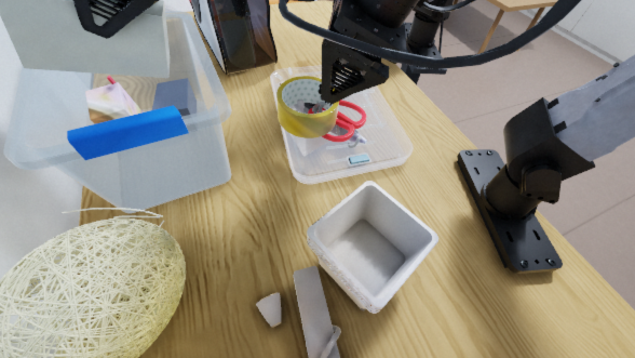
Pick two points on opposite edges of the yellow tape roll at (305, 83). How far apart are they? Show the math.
True size ≈ 9.8 cm
Edges: (307, 75), (307, 138)
Size in the image = 138 - 75 = 63 px
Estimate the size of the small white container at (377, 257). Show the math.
True size ≈ 9.8 cm
Edges: (327, 212), (407, 278)
Size in the image = √((407 - 327)² + (278 - 212)²) = 104 px
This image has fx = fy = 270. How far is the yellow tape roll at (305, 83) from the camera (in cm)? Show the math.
Distance from the camera = focal length × true size / size in the image = 270 × 9.8 / 63 = 42.0 cm
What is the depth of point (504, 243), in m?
0.36
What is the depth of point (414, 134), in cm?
49.7
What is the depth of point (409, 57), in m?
0.17
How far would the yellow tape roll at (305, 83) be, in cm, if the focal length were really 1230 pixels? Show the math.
Distance from the camera = focal length × true size / size in the image = 1230 × 9.8 / 63 = 191.3 cm
